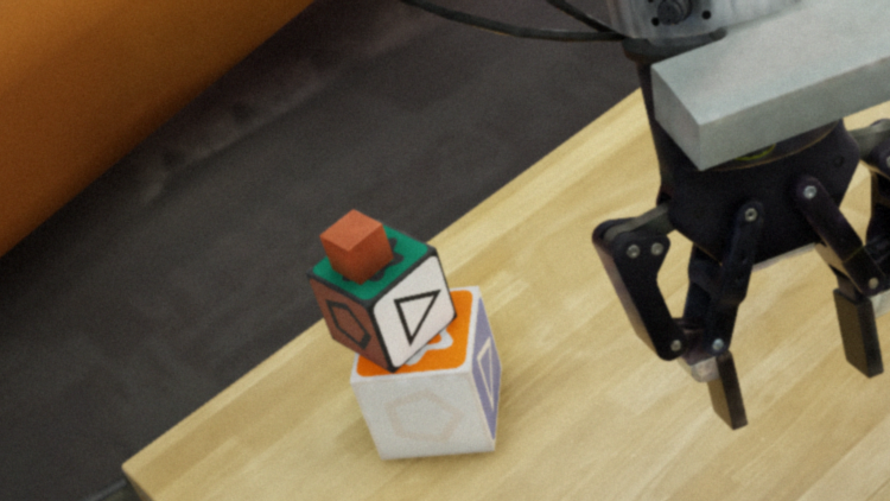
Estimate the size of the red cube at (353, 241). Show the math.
Real size: about 3.5 cm
Edges: (337, 220), (377, 272)
Size in the image = sqrt((377 - 337)^2 + (272 - 220)^2) = 66 px
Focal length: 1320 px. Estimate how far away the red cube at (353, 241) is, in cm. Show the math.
Distance from the camera = focal length * real size / size in the image = 1320 * 3.5 / 66 = 70.0 cm
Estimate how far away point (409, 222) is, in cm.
215.2
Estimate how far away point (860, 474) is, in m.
0.70
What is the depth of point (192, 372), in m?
2.01
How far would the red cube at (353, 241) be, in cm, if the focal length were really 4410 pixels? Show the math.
Distance from the camera = focal length * real size / size in the image = 4410 * 3.5 / 66 = 233.9 cm
